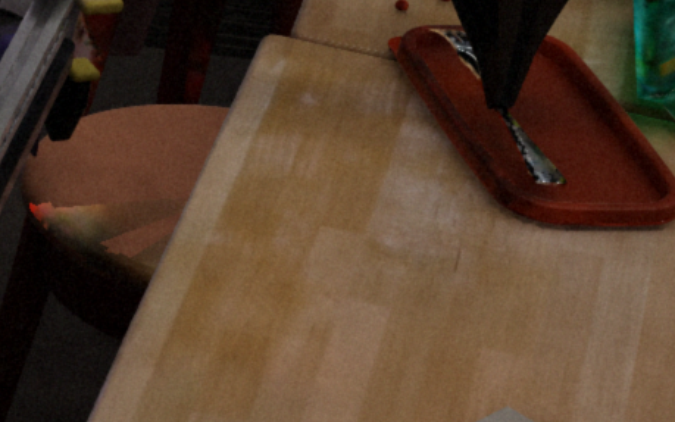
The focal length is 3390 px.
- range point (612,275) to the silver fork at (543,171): 0.09 metres
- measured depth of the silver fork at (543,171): 1.92 metres
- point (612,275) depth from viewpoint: 1.86 metres
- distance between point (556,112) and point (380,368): 0.36 metres
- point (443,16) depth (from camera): 2.14 metres
